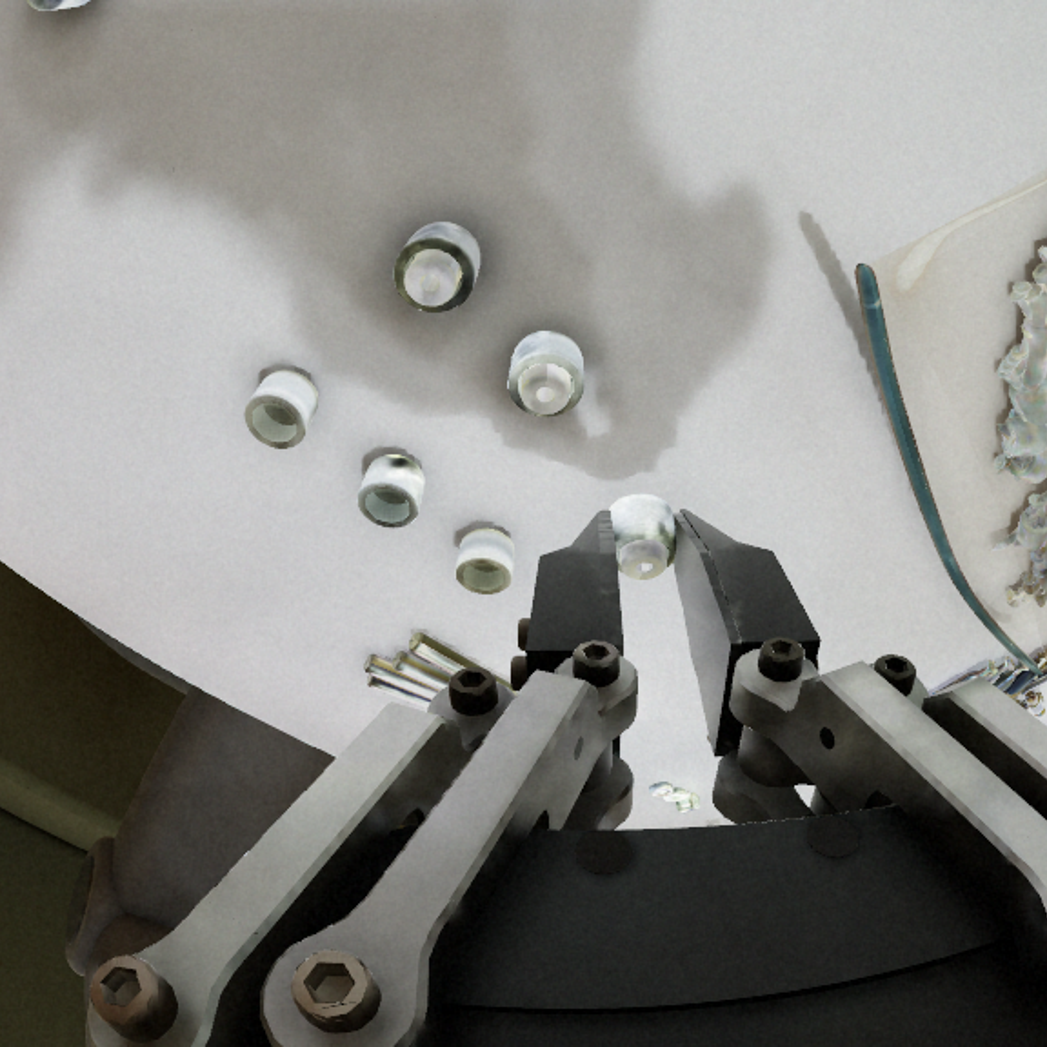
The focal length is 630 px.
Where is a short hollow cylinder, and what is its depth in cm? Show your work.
Location: (382, 491)
Endpoints: (380, 525), (403, 456)
Apparent span = √((403 - 380)² + (525 - 456)²) = 73 px
Real span ≈ 1.7 cm
Distance = focal length × real span / apparent span = 630 × 1.7 / 73 = 14.7 cm
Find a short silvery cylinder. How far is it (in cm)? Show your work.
Location: (562, 344)
Endpoints: (509, 373), (583, 373)
Apparent span = 583 - 509 = 74 px
Real span ≈ 1.4 cm
Distance = focal length × real span / apparent span = 630 × 1.4 / 74 = 11.9 cm
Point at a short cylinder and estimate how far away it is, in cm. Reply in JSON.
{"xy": [548, 384], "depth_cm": 11.7}
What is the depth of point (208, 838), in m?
0.425
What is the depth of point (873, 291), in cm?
9.5
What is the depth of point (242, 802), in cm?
44.2
